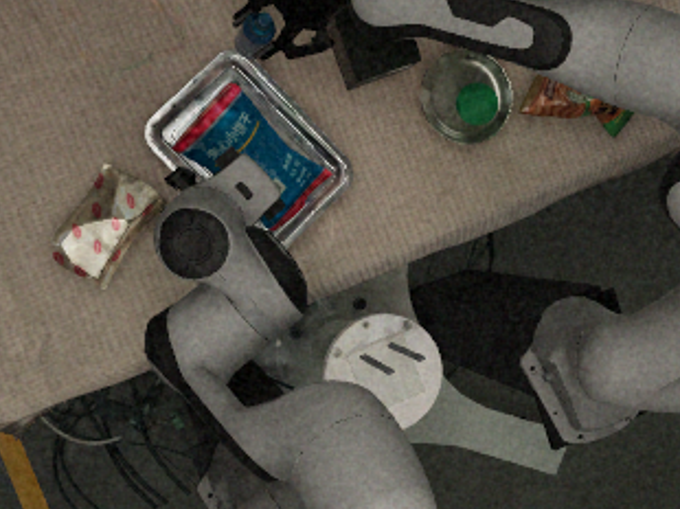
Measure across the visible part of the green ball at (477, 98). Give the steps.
Physical size ≈ 5.9 cm
Edge pixels: (477, 83), (477, 125)
Size in the image = 125 - 83 = 42 px
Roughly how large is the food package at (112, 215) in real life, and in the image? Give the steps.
Physical size ≈ 15.0 cm
Edge pixels: (72, 271), (138, 180)
Size in the image = √((138 - 72)² + (271 - 180)²) = 112 px
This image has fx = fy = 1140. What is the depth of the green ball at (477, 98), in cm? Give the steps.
Distance from the camera = focal length × physical size / size in the image = 1140 × 5.9 / 42 = 160.1 cm
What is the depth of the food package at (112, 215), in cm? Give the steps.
Distance from the camera = focal length × physical size / size in the image = 1140 × 15.0 / 112 = 152.7 cm
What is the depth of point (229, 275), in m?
1.130
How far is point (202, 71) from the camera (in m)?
1.546
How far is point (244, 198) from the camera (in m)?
1.253
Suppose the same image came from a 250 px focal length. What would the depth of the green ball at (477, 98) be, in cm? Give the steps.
Distance from the camera = focal length × physical size / size in the image = 250 × 5.9 / 42 = 35.1 cm
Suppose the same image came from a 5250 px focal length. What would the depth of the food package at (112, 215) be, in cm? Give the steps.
Distance from the camera = focal length × physical size / size in the image = 5250 × 15.0 / 112 = 703.1 cm
